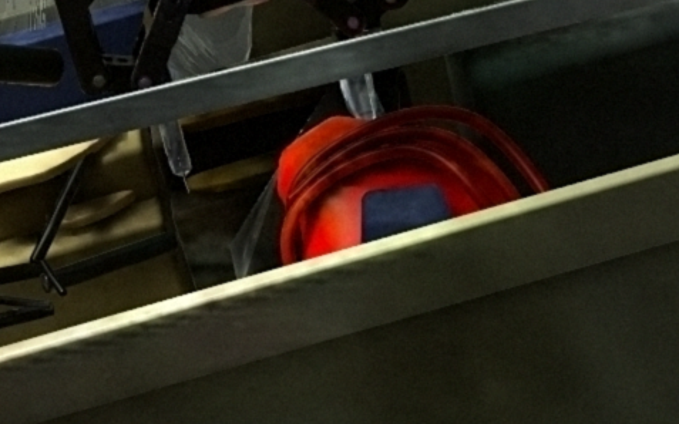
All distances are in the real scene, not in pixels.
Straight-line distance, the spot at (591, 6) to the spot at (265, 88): 107 millimetres.
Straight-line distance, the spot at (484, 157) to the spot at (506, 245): 111 millimetres.
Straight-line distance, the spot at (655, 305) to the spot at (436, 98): 320 millimetres.
